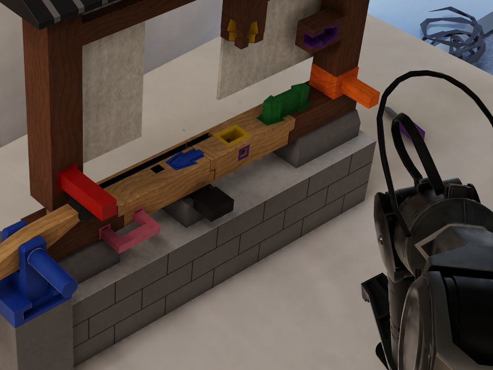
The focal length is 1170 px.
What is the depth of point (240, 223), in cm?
105.1
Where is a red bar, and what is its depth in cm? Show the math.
Location: (78, 188)
Edge pixels: (80, 204), (96, 184)
Apparent size = sqrt((96 - 80)^2 + (204 - 184)^2) = 26 px
Physical size: about 1.9 cm
Depth = focal length * physical size / apparent size = 1170 * 1.9 / 26 = 85.5 cm
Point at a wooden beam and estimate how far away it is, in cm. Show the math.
Location: (239, 144)
Edge pixels: (223, 121), (245, 165)
Apparent size = sqrt((245 - 223)^2 + (165 - 121)^2) = 49 px
Physical size: about 4.4 cm
Depth = focal length * physical size / apparent size = 1170 * 4.4 / 49 = 105.1 cm
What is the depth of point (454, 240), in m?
0.593
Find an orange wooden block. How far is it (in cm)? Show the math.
Location: (333, 91)
Edge pixels: (310, 74), (378, 91)
Apparent size = sqrt((378 - 310)^2 + (91 - 74)^2) = 70 px
Physical size: about 6.7 cm
Depth = focal length * physical size / apparent size = 1170 * 6.7 / 70 = 112.0 cm
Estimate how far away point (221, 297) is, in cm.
107.2
